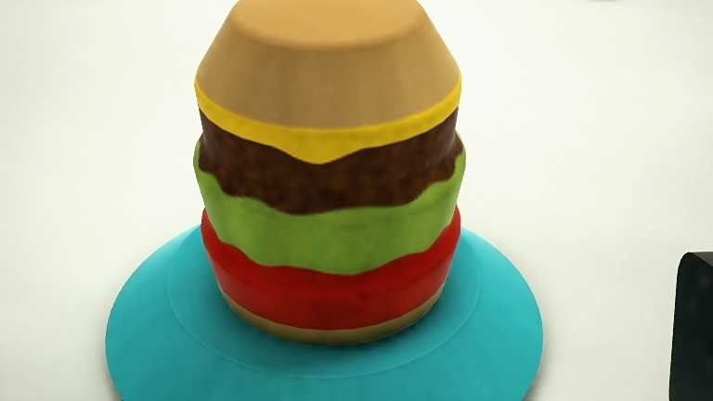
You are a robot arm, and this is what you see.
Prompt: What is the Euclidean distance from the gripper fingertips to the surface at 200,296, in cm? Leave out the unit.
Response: 6.8

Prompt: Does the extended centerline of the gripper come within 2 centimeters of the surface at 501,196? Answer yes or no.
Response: no

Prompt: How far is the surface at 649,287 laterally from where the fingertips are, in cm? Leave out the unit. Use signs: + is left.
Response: -7.4

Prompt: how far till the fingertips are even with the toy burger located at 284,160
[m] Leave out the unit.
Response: 0.030

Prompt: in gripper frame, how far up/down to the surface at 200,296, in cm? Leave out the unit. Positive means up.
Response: -1.8

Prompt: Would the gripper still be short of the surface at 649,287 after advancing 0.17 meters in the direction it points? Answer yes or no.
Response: no

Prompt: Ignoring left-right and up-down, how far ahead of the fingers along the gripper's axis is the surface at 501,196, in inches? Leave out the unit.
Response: 4.8

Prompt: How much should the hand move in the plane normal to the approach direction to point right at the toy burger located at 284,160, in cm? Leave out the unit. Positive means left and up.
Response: 0.8, 1.5

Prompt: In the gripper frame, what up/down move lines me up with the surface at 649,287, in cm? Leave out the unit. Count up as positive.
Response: -2.4

